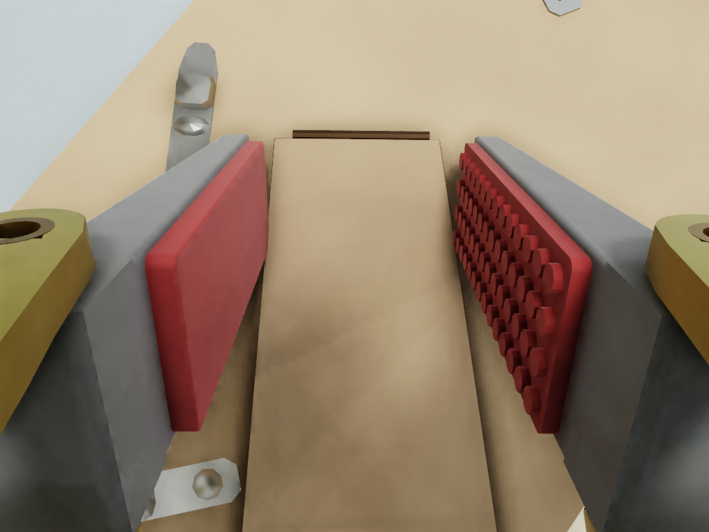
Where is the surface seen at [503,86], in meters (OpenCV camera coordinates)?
(0.032, -0.039, 0.118)

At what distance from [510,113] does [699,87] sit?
0.137 feet

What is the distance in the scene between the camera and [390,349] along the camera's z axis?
10.5 cm

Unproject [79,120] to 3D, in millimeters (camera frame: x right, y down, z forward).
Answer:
(-90, -48, 180)

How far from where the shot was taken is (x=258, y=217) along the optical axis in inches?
3.84

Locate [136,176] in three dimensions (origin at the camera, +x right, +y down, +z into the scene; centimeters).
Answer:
(-4.6, -1.9, 11.5)

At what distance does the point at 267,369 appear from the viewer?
10.4 cm

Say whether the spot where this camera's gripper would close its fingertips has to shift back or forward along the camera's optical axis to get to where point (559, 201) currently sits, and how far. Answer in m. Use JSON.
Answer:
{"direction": "back", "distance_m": 0.040}

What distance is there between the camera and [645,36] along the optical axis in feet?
0.39

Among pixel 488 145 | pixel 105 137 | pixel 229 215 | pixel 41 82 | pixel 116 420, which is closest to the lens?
pixel 116 420

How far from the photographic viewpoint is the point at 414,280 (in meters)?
0.11

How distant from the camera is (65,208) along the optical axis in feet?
0.37

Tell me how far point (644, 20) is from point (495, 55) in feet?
0.11

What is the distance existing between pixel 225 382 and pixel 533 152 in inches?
3.14

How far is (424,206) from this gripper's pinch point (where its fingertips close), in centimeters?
1.3

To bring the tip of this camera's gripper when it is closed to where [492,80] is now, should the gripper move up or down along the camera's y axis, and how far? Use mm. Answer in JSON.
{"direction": "up", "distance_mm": 27}

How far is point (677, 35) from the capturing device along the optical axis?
120 mm

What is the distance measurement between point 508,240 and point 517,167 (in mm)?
14

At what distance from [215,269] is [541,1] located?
0.10m

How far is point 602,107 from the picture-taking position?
0.12m

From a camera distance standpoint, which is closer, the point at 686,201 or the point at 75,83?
the point at 686,201

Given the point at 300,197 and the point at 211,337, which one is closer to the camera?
the point at 211,337

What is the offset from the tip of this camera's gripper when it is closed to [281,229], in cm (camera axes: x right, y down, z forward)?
(-1.6, 0.6, 0.3)

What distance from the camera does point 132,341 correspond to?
0.05 m

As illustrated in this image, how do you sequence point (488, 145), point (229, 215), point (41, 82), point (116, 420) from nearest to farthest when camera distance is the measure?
point (116, 420), point (229, 215), point (488, 145), point (41, 82)

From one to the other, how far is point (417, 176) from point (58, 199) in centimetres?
7.5

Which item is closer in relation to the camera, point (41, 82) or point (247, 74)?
point (247, 74)
